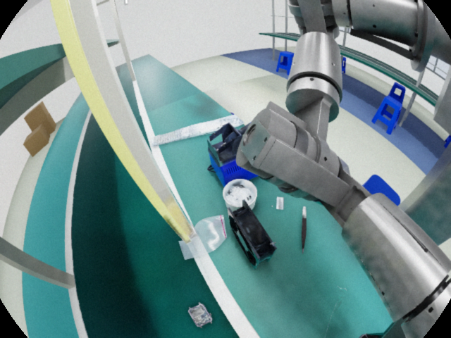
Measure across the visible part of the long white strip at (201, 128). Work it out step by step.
Physical size ~ 39.1 cm
Edges: (151, 141), (240, 119)
Size in pixels = sqrt((240 - 151)**2 + (141 - 119)**2) = 92 px
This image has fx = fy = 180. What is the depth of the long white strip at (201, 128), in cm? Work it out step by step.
Distance = focal length * physical size / size in pixels = 180 * 39.1 / 92 = 76.5 cm
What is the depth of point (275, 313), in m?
0.290
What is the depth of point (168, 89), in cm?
110.9
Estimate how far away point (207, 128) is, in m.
0.719
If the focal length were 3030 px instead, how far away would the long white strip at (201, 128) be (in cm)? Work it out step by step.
Distance = focal length * physical size / size in pixels = 3030 * 39.1 / 92 = 1287.8 cm
